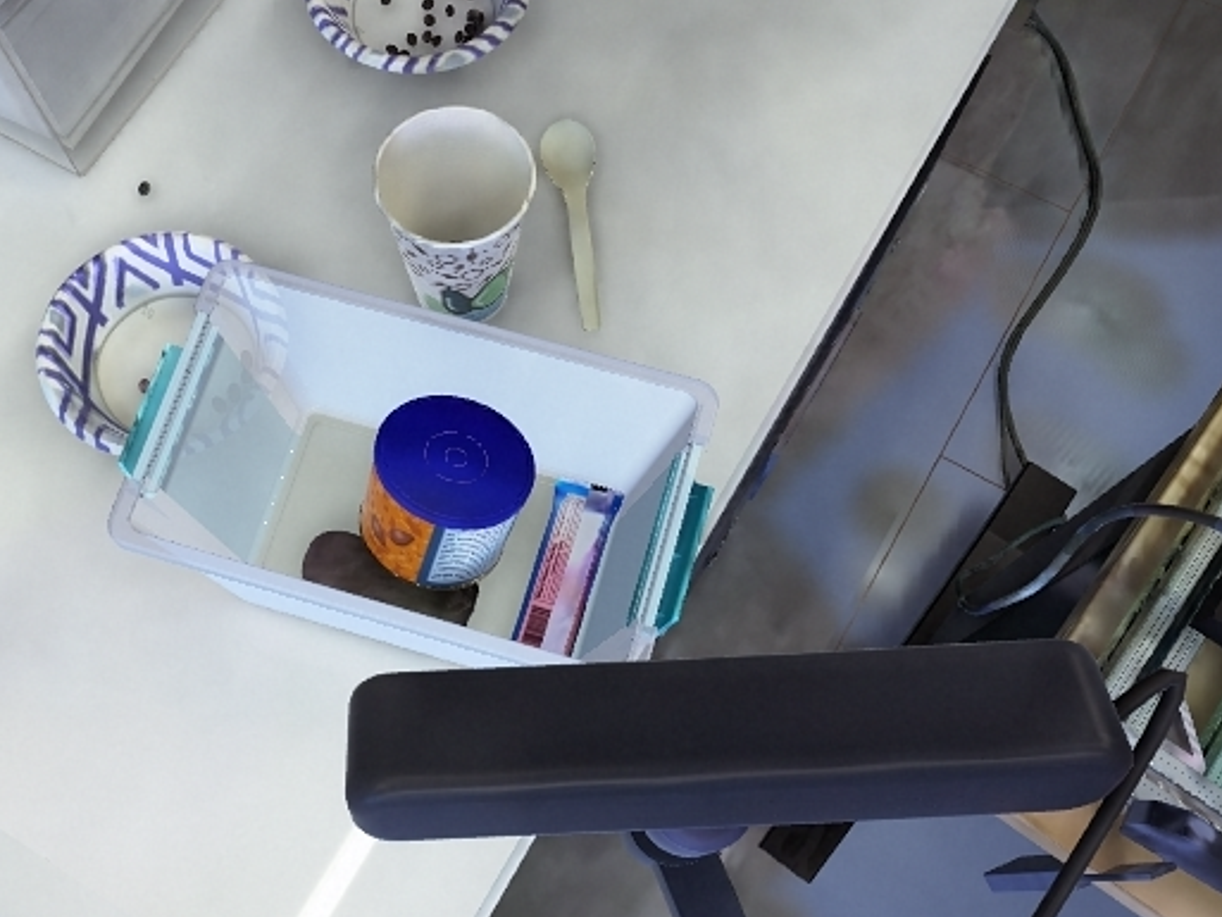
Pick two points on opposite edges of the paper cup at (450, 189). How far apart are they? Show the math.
True size ≈ 11.6 cm
Endpoints: (420, 302), (472, 107)
Size in the image = sqrt((472 - 420)^2 + (302 - 107)^2) = 202 px
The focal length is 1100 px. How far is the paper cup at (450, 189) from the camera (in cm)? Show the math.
Distance from the camera = focal length * true size / size in the image = 1100 * 11.6 / 202 = 63.2 cm
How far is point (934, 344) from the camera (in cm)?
162.2
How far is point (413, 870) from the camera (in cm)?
61.1
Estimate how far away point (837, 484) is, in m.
1.57
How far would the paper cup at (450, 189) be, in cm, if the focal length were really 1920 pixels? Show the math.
Distance from the camera = focal length * true size / size in the image = 1920 * 11.6 / 202 = 110.3 cm
